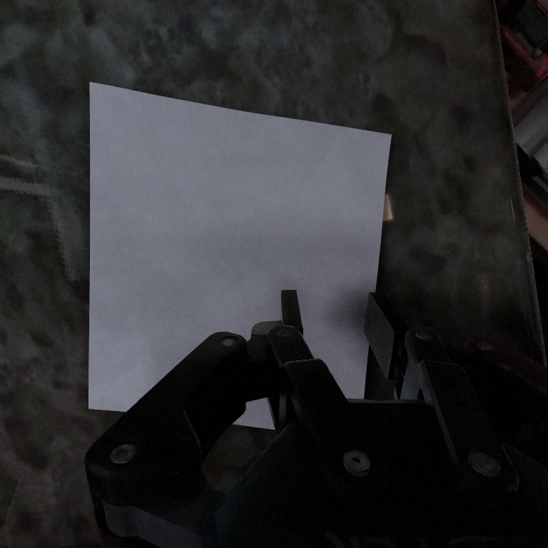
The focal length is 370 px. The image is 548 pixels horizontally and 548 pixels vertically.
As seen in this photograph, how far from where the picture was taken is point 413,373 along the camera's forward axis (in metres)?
0.112

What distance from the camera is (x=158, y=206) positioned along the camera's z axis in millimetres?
191

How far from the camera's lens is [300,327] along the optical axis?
13.4 centimetres

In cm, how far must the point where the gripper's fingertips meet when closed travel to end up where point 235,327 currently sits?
5.3

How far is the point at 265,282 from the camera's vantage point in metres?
0.193

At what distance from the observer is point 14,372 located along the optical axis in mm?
207

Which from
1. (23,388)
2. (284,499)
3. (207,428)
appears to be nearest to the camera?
(284,499)

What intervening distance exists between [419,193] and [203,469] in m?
0.190

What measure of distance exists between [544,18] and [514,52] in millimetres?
23

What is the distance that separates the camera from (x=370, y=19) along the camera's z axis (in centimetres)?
18.2

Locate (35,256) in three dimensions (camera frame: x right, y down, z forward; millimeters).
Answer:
(-129, -9, 200)

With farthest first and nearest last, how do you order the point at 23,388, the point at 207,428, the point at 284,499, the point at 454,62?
the point at 23,388, the point at 454,62, the point at 207,428, the point at 284,499

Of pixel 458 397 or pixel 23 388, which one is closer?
pixel 458 397

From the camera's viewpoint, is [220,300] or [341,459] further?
[220,300]

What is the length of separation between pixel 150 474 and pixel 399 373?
0.094 metres

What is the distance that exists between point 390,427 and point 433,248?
12.5 cm

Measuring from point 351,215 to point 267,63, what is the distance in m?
0.087

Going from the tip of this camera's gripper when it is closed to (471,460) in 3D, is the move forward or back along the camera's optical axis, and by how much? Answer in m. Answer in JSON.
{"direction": "back", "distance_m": 0.100}

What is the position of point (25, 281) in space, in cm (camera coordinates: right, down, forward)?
(-13.6, 0.4, 20.2)

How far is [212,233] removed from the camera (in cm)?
19.1

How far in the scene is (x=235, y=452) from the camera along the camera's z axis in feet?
0.676

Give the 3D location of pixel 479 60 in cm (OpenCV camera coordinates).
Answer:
(10.1, -10.5, 18.1)

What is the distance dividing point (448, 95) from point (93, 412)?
252mm

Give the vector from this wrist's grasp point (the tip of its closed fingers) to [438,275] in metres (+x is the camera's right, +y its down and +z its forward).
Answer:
(0.060, -0.016, 0.019)

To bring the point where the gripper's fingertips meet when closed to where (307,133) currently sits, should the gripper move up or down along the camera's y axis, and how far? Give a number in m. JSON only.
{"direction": "up", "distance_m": 0.088}

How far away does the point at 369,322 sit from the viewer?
166mm
